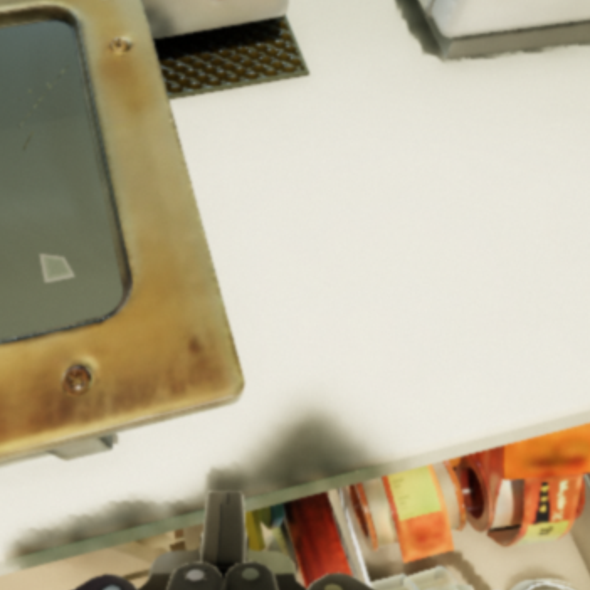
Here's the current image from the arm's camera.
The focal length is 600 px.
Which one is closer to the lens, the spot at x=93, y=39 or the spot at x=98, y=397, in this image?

spot at x=98, y=397

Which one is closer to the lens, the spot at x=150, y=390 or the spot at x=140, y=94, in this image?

spot at x=150, y=390

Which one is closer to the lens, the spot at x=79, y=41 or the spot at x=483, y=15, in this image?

spot at x=79, y=41

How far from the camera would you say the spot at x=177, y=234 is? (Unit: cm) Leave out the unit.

18.5

